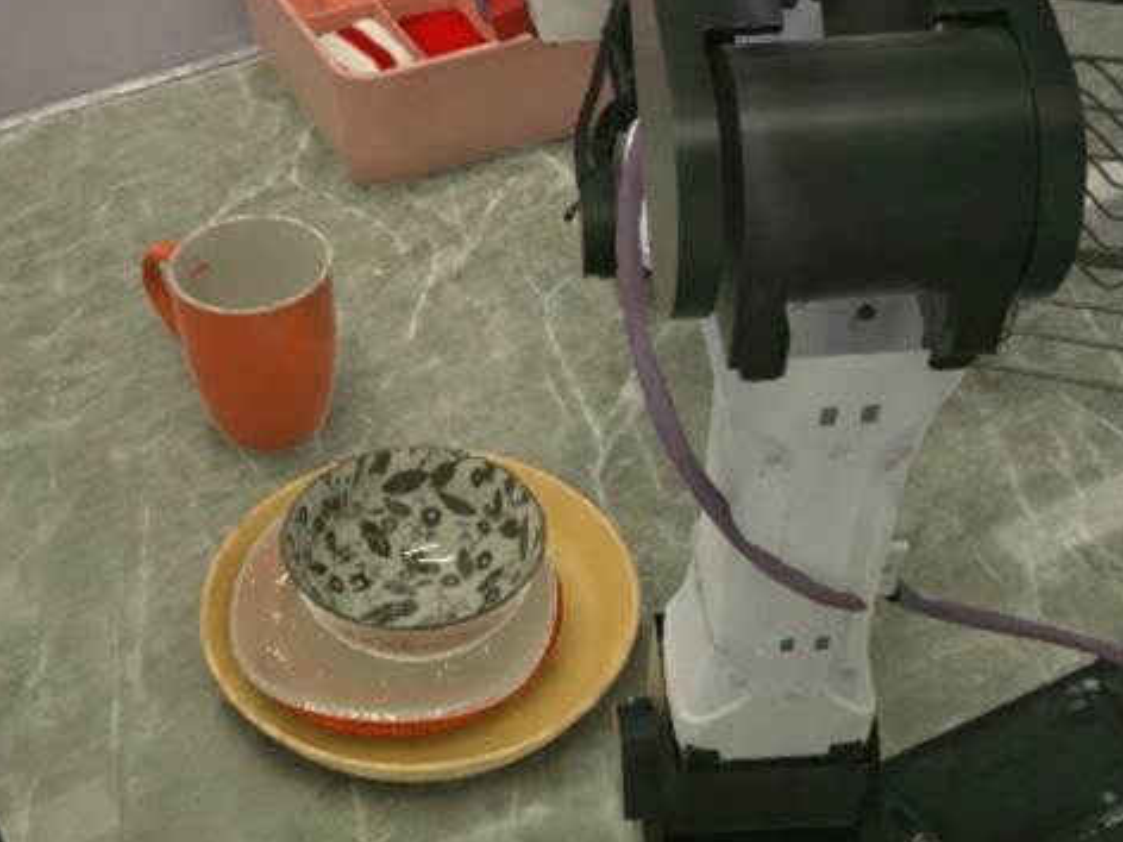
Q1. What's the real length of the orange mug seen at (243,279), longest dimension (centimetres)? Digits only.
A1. 12.2

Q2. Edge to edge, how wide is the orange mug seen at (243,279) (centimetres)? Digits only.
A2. 8.1

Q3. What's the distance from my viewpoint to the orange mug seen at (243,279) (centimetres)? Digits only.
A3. 94.0

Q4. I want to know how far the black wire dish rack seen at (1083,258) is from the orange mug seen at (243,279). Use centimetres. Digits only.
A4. 41.4

